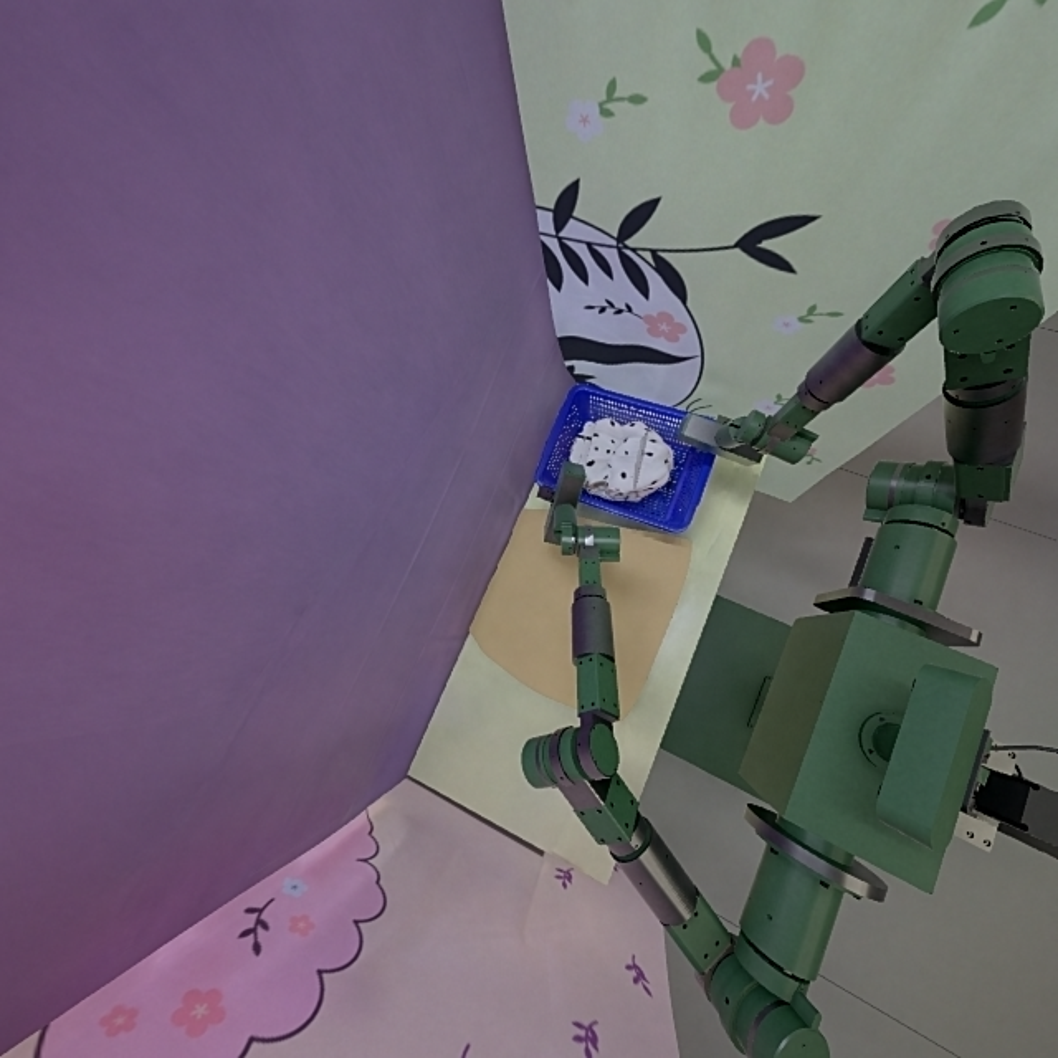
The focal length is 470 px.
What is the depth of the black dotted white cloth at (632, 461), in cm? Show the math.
Real size ≈ 22.4 cm
Edges: (570, 454), (672, 466)
Apparent size = sqrt((672 - 570)^2 + (466 - 454)^2) = 103 px
Distance = focal length * real size / apparent size = 470 * 22.4 / 103 = 102.2 cm
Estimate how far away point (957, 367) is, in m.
0.465
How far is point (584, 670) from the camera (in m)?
0.624
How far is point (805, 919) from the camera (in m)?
0.568
